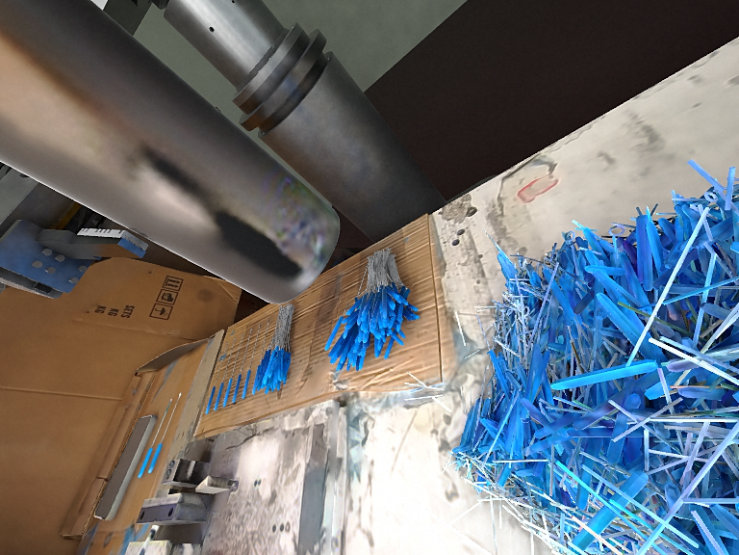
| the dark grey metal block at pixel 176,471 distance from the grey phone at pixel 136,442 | 29 centimetres. |
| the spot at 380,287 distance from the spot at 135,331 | 79 centimetres. |
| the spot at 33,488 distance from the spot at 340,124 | 85 centimetres. |
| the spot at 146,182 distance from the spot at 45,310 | 94 centimetres. |
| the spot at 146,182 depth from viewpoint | 13 centimetres. |
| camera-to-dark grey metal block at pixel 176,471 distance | 41 centimetres. |
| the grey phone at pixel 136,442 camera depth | 62 centimetres. |
